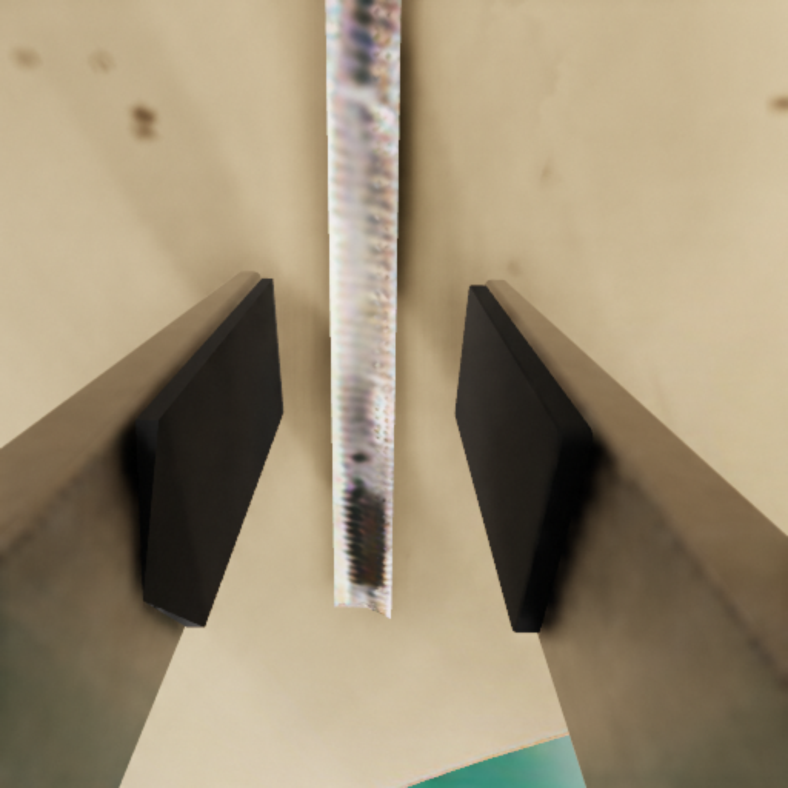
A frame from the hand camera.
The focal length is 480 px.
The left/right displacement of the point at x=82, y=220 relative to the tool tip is 58 millimeters to the left.
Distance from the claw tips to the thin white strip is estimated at 22 millimeters.
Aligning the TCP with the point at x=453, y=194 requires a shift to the right.
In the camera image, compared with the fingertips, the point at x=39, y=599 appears lower.
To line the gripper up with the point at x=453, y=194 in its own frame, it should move 17 millimeters to the right and 27 millimeters up.
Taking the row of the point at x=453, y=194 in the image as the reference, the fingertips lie below it.
